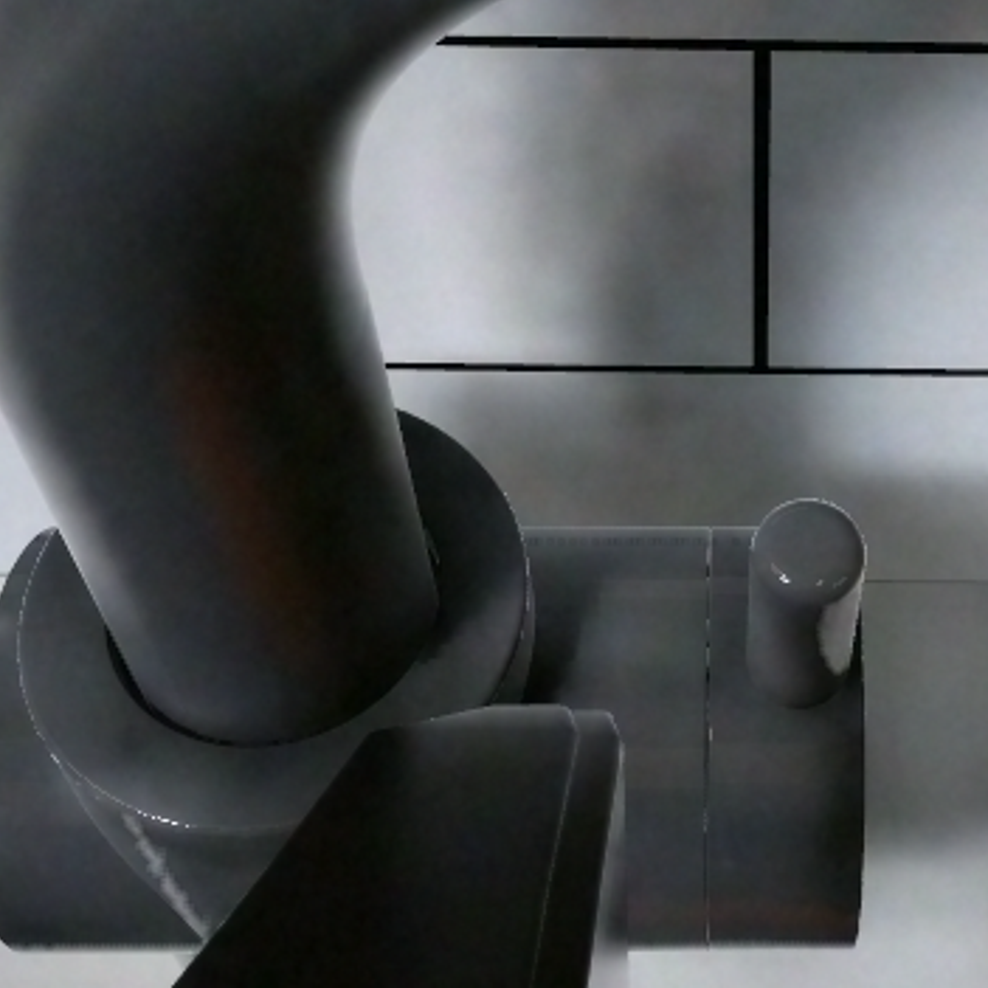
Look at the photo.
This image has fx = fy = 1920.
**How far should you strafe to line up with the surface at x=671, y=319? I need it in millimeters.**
11 mm left

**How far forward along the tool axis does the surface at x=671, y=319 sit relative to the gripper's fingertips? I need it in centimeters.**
5.9 cm

